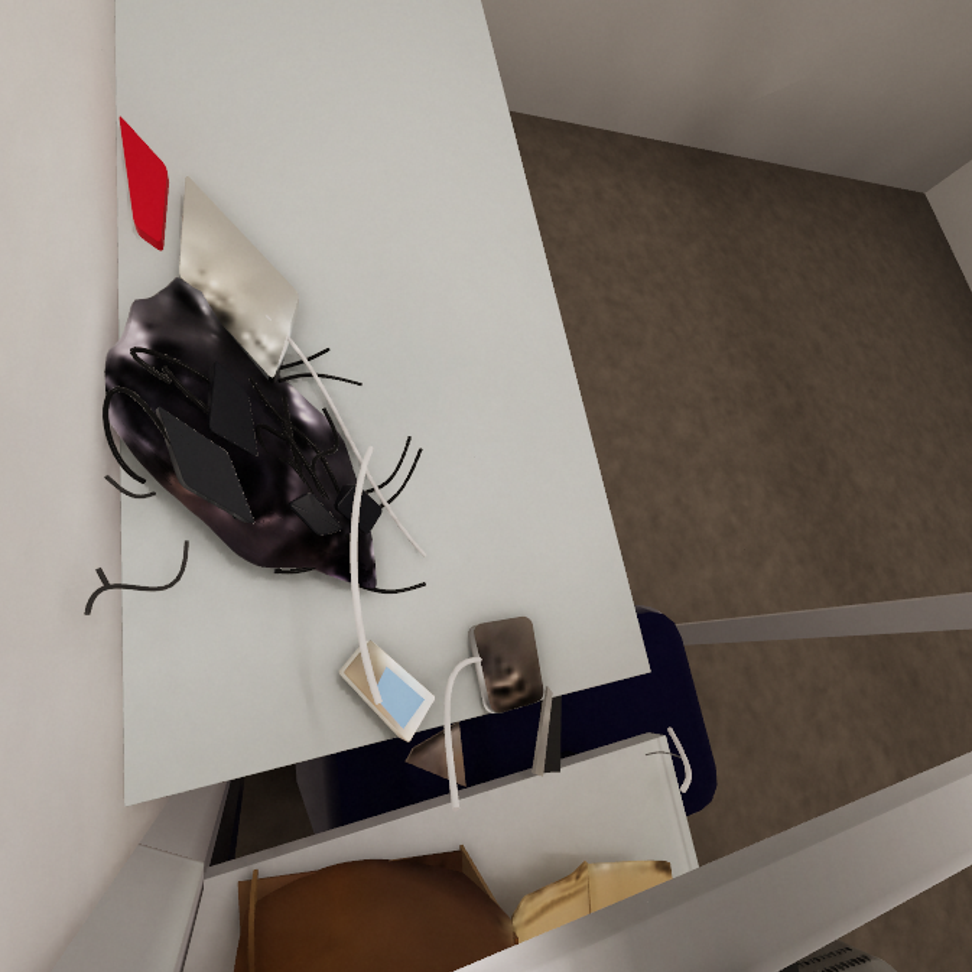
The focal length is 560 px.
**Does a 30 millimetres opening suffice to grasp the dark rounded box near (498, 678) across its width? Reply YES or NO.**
NO

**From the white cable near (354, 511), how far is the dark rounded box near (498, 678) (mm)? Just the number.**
186

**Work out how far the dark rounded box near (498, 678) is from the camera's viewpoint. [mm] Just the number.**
427

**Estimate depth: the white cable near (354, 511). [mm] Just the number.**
333

